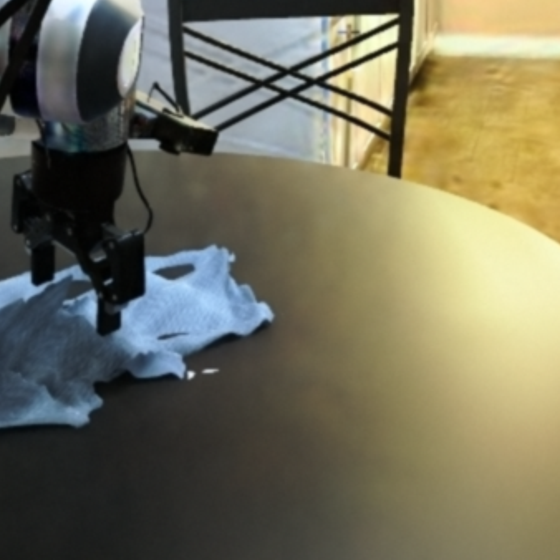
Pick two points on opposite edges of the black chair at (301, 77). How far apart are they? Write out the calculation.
Physical size ≈ 42.6 cm
Edges: (172, 77), (408, 77)
Size in pixels = 408 − 172 = 236 px
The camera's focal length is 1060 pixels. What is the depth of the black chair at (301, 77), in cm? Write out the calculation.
Depth = focal length × physical size / size in pixels = 1060 × 42.6 / 236 = 191.3 cm
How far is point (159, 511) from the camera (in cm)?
71.9
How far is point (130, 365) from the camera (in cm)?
88.1
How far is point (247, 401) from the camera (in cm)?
84.6
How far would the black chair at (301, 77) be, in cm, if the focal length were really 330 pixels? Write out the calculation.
Depth = focal length × physical size / size in pixels = 330 × 42.6 / 236 = 59.6 cm
